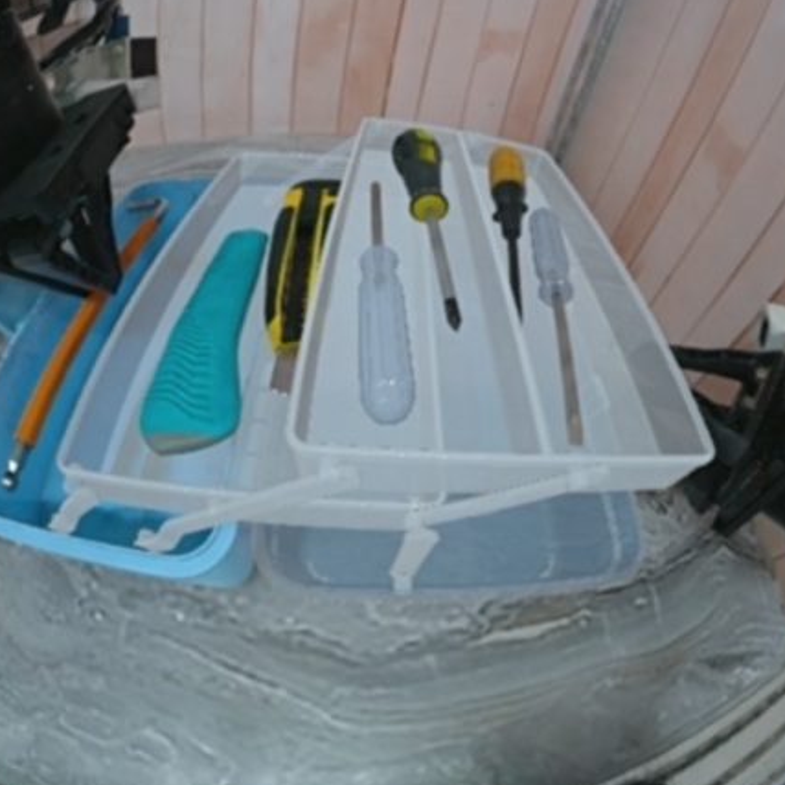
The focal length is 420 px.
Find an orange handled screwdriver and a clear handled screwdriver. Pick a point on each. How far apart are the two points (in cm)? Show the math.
Orange handled screwdriver: pixel (508, 171), depth: about 20.6 cm
Clear handled screwdriver: pixel (385, 403), depth: about 10.8 cm
Difference in the image plane: about 13.5 cm
Depth difference = 20.6 - 10.8 = 9.8 cm
Straight-line distance = sqrt(difference in the image plane^2 + depth difference^2) = sqrt(13.5^2 + 9.8^2) = 16.7 cm
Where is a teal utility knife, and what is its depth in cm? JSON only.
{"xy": [186, 407], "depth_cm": 12.1}
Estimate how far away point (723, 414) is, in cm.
16.3
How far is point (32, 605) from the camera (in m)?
0.124
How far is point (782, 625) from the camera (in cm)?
20.7
